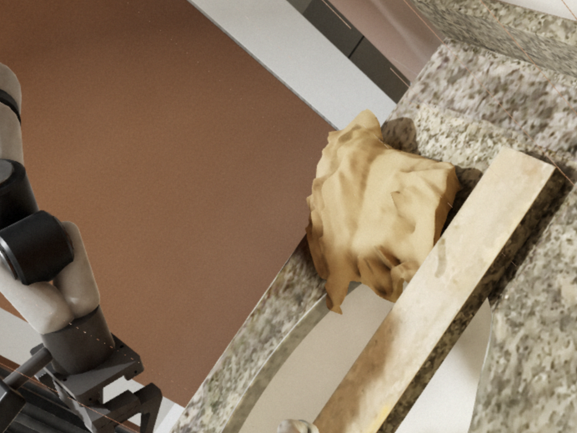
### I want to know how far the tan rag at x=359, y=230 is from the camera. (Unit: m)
1.13 m

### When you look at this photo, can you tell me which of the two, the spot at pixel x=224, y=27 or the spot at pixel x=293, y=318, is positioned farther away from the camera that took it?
The spot at pixel x=224, y=27

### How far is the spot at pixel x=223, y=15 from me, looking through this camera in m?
2.29 m

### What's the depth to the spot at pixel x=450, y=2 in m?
1.15 m

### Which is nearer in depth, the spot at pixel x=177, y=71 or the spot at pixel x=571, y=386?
The spot at pixel x=571, y=386

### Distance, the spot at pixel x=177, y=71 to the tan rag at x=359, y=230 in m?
1.22 m

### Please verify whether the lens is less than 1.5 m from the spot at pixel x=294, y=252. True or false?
True

